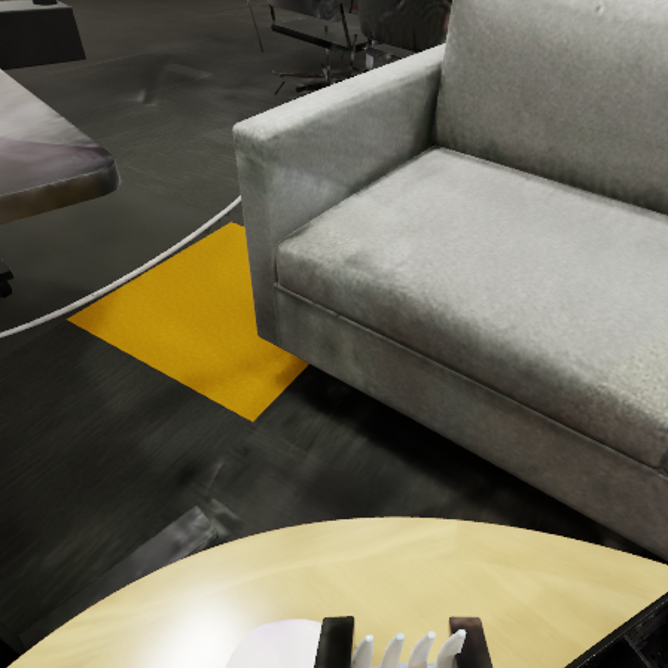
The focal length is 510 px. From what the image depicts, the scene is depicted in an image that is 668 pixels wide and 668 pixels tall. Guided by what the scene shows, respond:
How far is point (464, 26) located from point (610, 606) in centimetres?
114.2

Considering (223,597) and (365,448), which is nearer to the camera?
(223,597)

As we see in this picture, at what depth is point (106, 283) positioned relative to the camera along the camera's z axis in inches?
59.26

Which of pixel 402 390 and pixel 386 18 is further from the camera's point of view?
pixel 386 18

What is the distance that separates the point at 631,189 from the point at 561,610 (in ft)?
3.182

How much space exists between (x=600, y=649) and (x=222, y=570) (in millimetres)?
241

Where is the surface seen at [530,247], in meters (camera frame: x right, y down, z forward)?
(0.358, -0.158, 0.882)

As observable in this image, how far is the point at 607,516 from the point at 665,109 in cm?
77.1

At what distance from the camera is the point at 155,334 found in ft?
4.427

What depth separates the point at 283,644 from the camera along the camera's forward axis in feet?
0.986

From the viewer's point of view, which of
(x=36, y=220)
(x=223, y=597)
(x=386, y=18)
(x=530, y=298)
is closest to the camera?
(x=223, y=597)

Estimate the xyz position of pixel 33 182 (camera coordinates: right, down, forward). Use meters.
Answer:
(-0.195, -0.101, 0.351)

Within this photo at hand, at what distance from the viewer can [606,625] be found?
33.4cm

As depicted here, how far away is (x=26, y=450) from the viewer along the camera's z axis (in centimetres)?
109.9

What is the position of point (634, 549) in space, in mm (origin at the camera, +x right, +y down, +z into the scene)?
(564, 403, 916)

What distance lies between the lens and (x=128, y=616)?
0.347 metres

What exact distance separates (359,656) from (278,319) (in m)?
0.938

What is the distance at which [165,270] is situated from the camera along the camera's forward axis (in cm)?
155.4

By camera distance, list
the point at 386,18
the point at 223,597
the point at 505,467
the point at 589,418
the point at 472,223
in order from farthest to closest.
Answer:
the point at 386,18, the point at 472,223, the point at 505,467, the point at 589,418, the point at 223,597

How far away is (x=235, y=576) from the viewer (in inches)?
14.29

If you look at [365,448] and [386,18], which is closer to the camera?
[365,448]

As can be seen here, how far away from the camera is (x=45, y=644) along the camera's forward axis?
33.7 centimetres

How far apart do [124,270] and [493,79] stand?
1.141 m
